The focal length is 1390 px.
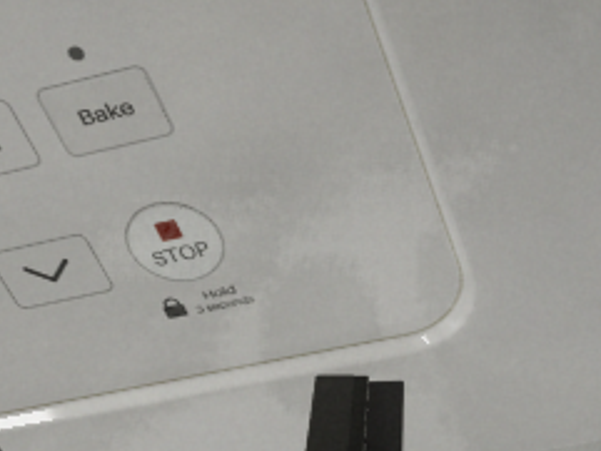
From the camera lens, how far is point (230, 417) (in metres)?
0.28

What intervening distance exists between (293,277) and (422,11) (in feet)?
0.20

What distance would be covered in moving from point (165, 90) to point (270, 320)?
0.05m

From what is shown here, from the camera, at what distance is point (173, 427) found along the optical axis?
27.8 centimetres

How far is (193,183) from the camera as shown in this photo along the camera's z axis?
0.796 feet

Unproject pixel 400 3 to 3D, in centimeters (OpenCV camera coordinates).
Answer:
(1.5, -3.4, 21.4)

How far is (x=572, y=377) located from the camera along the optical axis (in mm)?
259

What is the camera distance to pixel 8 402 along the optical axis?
11.08 inches

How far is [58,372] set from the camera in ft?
0.90

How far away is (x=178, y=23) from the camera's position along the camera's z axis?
223mm

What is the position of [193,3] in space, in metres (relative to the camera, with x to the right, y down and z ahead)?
(-0.016, -0.034, 0.221)

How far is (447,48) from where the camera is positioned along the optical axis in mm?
218

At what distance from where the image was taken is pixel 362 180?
23.8 cm

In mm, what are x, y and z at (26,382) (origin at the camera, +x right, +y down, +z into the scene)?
(-54, 31, 277)
